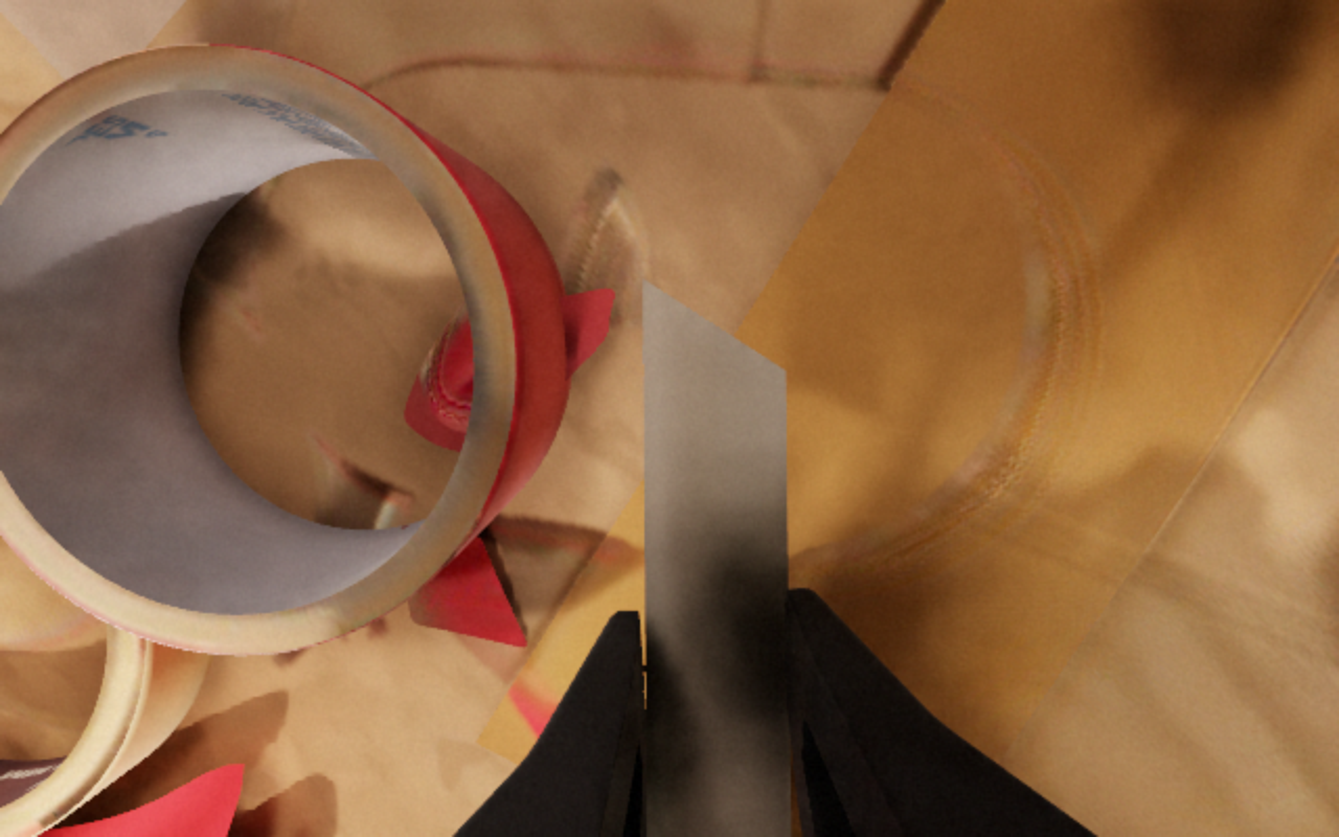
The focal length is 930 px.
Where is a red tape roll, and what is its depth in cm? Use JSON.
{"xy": [134, 164], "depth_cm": 14.9}
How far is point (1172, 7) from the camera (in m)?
0.166
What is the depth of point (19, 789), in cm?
18.2
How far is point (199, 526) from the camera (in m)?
0.165
